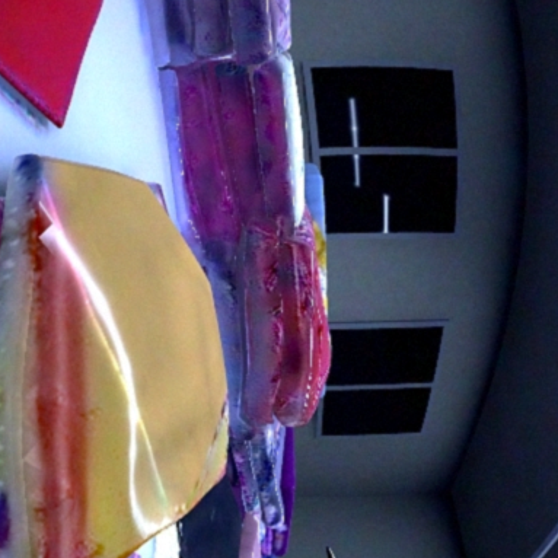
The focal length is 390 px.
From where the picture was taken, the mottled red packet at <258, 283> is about 569 mm away.
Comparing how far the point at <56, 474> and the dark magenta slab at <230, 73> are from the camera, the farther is the dark magenta slab at <230, 73>.
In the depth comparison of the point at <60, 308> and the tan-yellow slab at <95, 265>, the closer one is the point at <60, 308>.
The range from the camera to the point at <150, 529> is 222 mm.
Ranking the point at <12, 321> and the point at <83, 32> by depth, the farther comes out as the point at <83, 32>.
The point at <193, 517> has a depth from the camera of 484 mm.
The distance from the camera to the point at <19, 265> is 156 mm.
